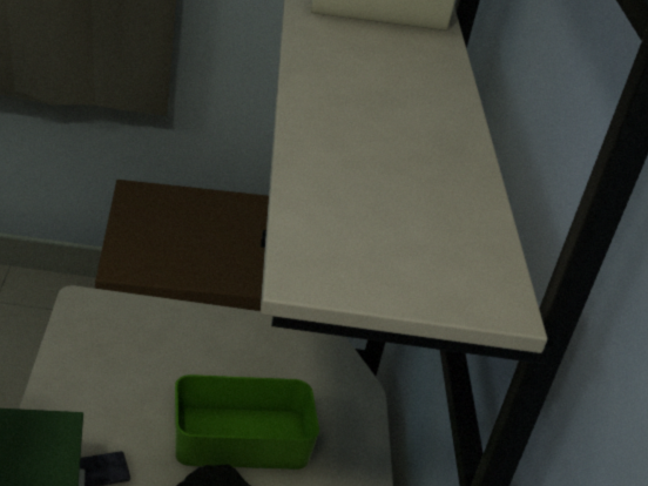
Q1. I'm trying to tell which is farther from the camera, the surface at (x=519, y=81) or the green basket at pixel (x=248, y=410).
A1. green basket at pixel (x=248, y=410)

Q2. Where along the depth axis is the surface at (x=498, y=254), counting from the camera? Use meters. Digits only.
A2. 0.75

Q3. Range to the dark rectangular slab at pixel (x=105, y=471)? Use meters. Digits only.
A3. 1.14

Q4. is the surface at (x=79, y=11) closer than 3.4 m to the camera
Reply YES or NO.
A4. YES

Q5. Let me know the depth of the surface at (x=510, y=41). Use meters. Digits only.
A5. 1.07

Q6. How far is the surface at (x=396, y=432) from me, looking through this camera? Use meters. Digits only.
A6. 1.39

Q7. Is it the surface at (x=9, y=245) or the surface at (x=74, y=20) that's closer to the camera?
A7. surface at (x=74, y=20)

